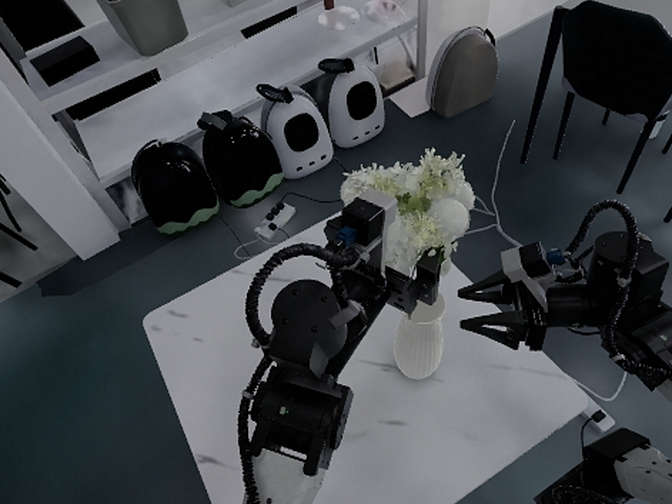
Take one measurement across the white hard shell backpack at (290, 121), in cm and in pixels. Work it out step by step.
Physical span ≈ 49.0 cm
Opposite edges: (274, 87), (315, 171)
Span in pixels = sqrt((315 - 274)^2 + (171 - 87)^2) = 93 px
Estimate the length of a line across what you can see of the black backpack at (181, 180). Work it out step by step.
Physical span ≈ 34.0 cm
Opposite edges: (141, 201), (205, 169)
Span in pixels = sqrt((205 - 141)^2 + (201 - 169)^2) = 72 px
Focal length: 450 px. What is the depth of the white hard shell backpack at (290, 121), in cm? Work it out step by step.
Depth = focal length * physical span / span in pixels = 450 * 49.0 / 93 = 237.1 cm
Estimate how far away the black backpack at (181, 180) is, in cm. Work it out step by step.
Depth = focal length * physical span / span in pixels = 450 * 34.0 / 72 = 212.5 cm
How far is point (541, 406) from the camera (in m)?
0.868
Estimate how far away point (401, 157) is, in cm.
242.0
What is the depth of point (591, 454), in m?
0.692
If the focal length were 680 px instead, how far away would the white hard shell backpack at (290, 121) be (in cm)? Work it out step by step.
Depth = focal length * physical span / span in pixels = 680 * 49.0 / 93 = 358.3 cm
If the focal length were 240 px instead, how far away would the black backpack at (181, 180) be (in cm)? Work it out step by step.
Depth = focal length * physical span / span in pixels = 240 * 34.0 / 72 = 113.3 cm
